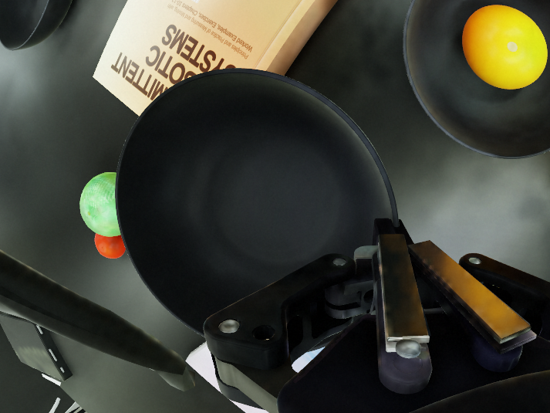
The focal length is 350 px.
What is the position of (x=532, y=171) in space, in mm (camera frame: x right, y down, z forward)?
(254, -36, 276)

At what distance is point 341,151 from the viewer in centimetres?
19.7

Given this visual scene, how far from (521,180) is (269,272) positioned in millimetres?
261

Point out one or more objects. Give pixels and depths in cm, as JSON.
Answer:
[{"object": "thick book", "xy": [211, 9], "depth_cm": 28.7}]

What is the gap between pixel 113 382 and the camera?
0.629m

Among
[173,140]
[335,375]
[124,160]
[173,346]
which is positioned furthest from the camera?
[173,346]

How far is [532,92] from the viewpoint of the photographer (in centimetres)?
24.4

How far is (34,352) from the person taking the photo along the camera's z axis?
2.250ft

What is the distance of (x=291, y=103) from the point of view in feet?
0.616

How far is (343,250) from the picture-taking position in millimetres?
221

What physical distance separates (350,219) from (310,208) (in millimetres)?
28

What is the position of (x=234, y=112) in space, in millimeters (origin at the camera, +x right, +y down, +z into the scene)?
(-26, -58, 210)

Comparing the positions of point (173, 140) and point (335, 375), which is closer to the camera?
point (335, 375)

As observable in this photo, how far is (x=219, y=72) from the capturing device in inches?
6.19

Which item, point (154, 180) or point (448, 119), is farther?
point (448, 119)

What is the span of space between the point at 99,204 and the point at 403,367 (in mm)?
378

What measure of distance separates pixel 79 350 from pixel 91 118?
49.7 centimetres

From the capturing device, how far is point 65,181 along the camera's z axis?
47.5cm
